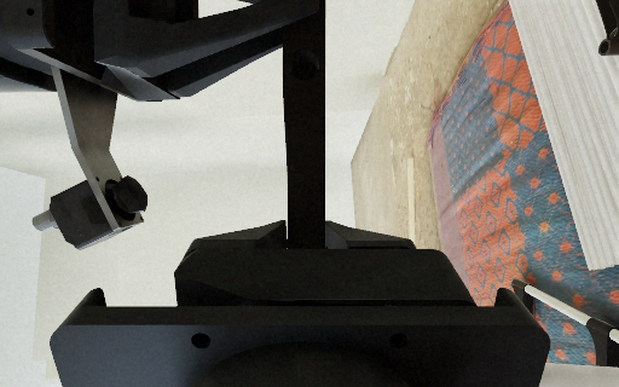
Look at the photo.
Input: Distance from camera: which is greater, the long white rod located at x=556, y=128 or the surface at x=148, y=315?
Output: The long white rod located at x=556, y=128.
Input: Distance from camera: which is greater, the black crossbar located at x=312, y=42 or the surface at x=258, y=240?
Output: The black crossbar located at x=312, y=42.
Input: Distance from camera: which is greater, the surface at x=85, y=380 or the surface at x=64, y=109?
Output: The surface at x=64, y=109.
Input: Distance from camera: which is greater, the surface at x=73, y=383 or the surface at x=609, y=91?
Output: The surface at x=609, y=91.
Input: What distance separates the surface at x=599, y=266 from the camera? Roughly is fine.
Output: Approximately 53 cm.
